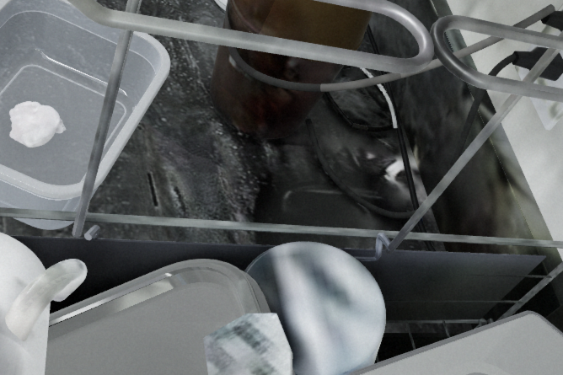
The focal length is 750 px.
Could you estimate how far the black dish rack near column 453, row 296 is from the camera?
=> 49.1 cm
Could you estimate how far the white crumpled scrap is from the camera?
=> 56.4 cm
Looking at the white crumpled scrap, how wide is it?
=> 3.9 cm
